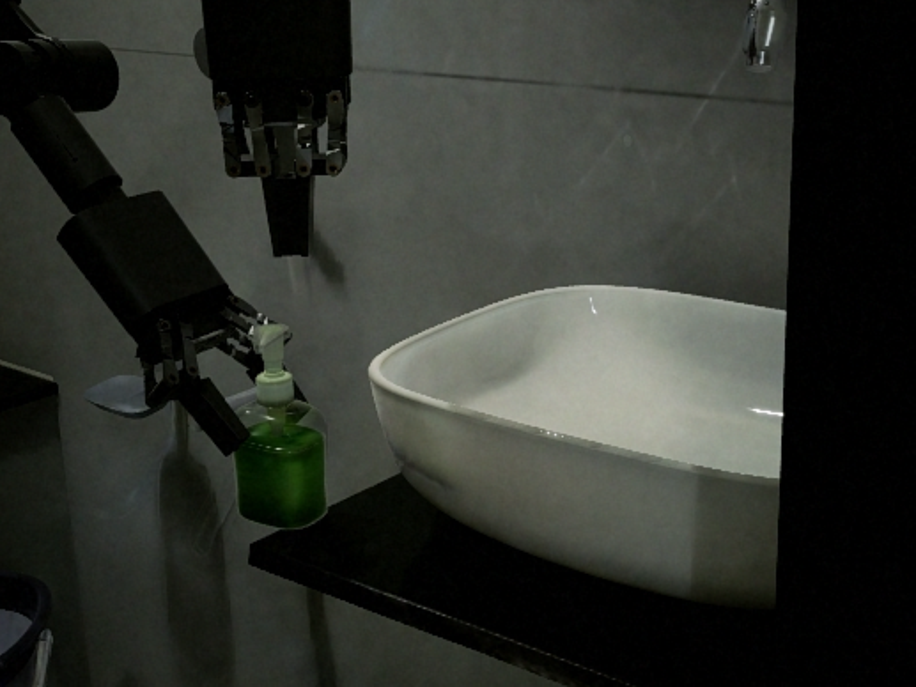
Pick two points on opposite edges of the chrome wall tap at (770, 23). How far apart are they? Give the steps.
True span ~ 3.3 cm
Edges: (744, 17), (786, 28)
Span in pixels = sqrt((786 - 744)**2 + (28 - 17)**2) = 43 px
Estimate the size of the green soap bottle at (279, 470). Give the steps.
True span ~ 9.0 cm
Edges: (279, 407), (279, 529)
Span in pixels = 529 - 407 = 122 px
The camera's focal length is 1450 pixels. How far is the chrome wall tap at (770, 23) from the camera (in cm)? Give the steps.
Depth = focal length * true span / span in pixels = 1450 * 3.3 / 43 = 111.3 cm
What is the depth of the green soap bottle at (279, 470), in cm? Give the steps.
Depth = focal length * true span / span in pixels = 1450 * 9.0 / 122 = 107.0 cm
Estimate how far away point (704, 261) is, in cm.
131.9
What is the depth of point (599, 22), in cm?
132.5
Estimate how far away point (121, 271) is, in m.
1.059
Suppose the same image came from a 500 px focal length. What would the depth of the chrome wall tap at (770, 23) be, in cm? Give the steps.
Depth = focal length * true span / span in pixels = 500 * 3.3 / 43 = 38.4 cm
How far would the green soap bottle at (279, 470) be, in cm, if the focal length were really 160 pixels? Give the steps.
Depth = focal length * true span / span in pixels = 160 * 9.0 / 122 = 11.8 cm
